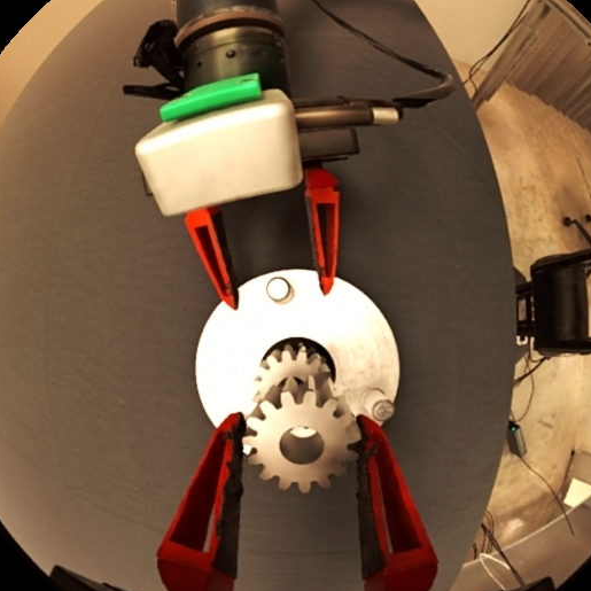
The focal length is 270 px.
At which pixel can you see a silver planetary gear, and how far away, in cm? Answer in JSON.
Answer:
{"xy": [272, 430], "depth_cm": 8.4}

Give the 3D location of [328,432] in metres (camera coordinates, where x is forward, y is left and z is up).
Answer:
(0.083, -0.011, -0.047)

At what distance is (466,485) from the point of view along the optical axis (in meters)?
0.159

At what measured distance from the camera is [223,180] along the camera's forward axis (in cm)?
6.1

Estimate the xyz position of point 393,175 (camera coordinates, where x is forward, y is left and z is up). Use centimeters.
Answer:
(19.1, -7.8, 9.7)

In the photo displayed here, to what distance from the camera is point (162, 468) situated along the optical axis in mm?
170

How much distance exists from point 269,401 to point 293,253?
11.9cm

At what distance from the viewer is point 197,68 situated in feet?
0.289

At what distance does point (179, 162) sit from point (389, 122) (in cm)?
5.7

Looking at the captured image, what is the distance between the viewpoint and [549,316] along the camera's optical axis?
321 mm

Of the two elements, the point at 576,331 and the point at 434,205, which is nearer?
the point at 434,205

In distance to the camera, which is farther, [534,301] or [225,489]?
[534,301]

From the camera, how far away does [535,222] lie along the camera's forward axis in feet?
3.568

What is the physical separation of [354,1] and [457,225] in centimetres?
41.4

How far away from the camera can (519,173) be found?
3.692 feet

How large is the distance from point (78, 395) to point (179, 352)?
0.412 feet

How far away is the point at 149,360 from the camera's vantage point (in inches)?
7.11

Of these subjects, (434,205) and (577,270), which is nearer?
(434,205)
